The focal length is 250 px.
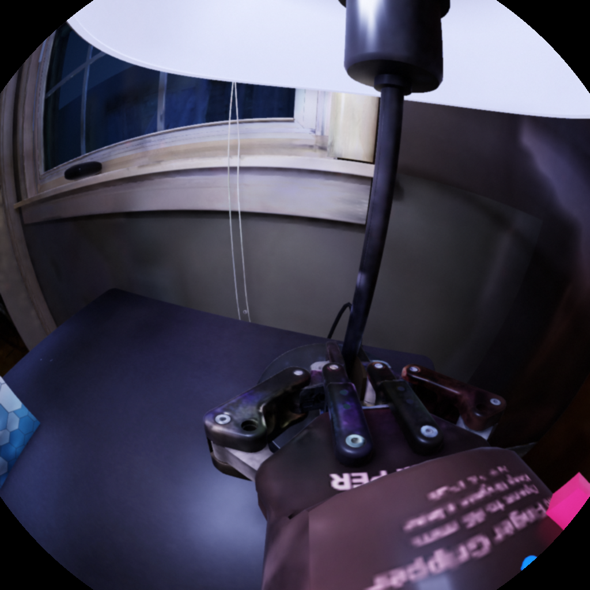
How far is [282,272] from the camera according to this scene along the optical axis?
37.5 cm

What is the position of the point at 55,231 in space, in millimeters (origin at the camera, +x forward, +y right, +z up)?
(430, -656, 174)

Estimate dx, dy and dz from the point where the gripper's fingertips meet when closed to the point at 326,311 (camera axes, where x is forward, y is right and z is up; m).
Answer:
(0.229, 0.019, 0.015)

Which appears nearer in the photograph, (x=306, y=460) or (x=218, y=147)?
(x=306, y=460)

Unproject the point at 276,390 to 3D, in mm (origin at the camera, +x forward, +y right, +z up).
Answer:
(99, -8, -41)

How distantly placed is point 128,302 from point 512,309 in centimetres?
63.2

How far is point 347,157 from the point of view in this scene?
0.835 ft

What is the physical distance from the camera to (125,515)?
87mm

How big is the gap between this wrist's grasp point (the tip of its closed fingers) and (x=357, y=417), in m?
0.09

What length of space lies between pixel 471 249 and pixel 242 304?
0.38 metres

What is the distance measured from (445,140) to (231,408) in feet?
1.17

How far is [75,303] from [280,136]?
0.75m

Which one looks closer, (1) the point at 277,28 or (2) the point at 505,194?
(1) the point at 277,28

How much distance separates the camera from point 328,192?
284 millimetres

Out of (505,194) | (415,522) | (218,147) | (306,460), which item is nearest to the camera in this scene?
(415,522)

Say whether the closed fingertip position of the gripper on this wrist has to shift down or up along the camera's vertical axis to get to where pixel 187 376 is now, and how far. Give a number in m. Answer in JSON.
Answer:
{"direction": "down", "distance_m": 0.035}

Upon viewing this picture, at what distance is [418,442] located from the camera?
6.1cm

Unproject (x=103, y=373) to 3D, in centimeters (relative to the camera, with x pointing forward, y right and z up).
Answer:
(19.0, -19.5, -8.0)

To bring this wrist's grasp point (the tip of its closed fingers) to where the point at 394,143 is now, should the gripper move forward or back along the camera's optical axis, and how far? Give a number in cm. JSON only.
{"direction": "back", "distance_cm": 8.7}

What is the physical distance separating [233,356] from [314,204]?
0.671 feet

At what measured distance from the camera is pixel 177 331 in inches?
10.23

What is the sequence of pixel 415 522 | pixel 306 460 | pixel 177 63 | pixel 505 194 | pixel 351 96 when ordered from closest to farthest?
1. pixel 415 522
2. pixel 306 460
3. pixel 177 63
4. pixel 351 96
5. pixel 505 194

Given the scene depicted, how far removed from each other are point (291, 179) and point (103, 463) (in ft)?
1.15

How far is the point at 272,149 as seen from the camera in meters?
0.32

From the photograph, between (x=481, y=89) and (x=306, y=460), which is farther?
(x=481, y=89)

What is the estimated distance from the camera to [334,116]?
235 mm

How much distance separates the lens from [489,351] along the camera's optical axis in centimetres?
37.3
